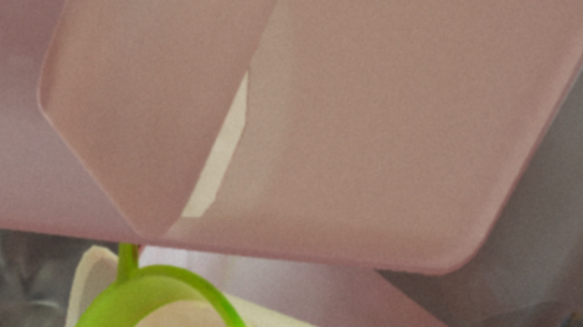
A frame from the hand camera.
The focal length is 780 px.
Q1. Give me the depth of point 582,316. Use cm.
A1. 24.9 centimetres

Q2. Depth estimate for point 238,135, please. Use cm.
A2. 17.1 centimetres

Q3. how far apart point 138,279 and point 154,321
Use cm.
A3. 2.6 centimetres

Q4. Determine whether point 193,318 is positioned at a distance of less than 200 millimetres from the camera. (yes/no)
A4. no

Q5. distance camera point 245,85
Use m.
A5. 0.167 metres

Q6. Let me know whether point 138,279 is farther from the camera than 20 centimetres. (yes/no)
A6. yes

